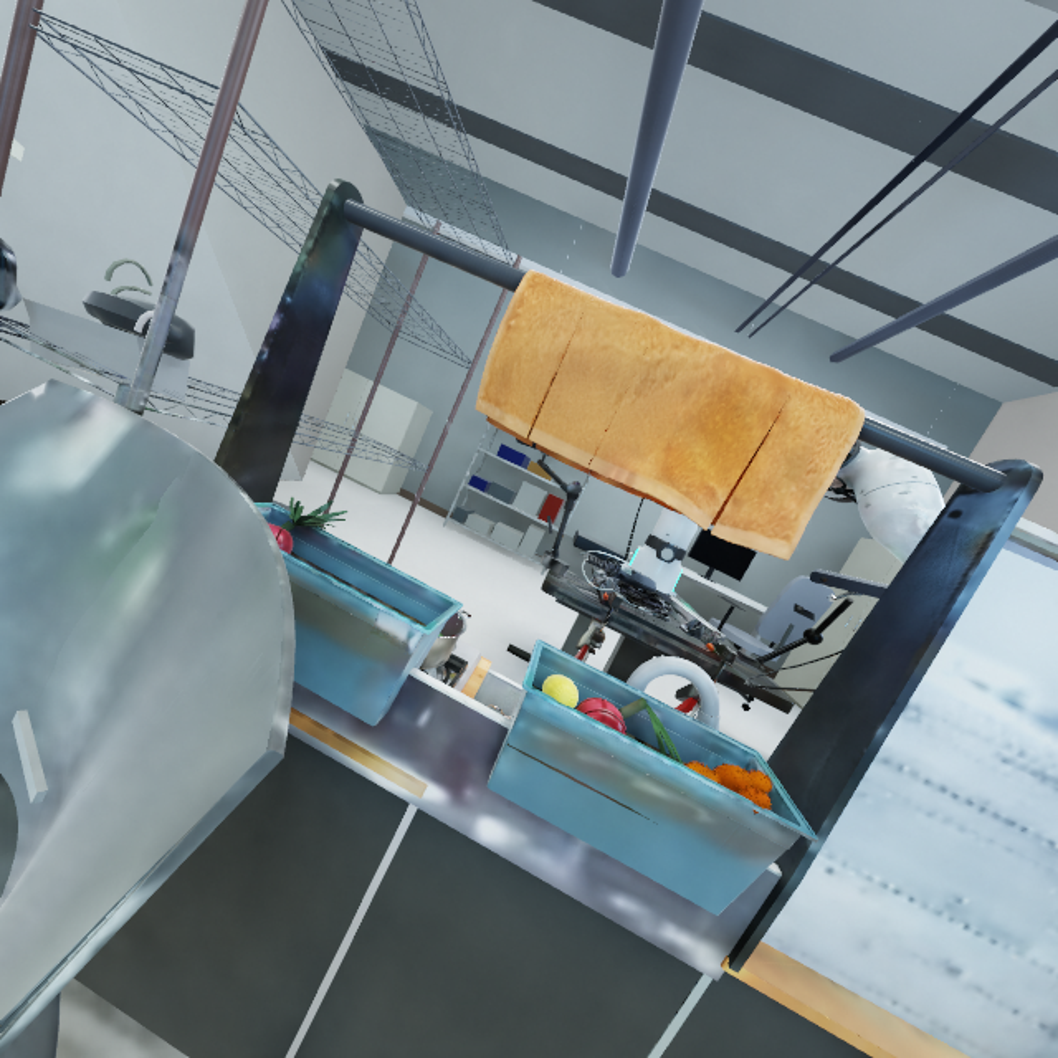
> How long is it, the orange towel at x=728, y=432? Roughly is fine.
~33 cm
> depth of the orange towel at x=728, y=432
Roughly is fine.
~33 cm
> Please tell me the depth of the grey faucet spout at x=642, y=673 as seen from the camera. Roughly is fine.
~40 cm
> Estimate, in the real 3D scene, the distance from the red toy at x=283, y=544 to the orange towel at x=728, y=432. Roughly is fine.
~46 cm
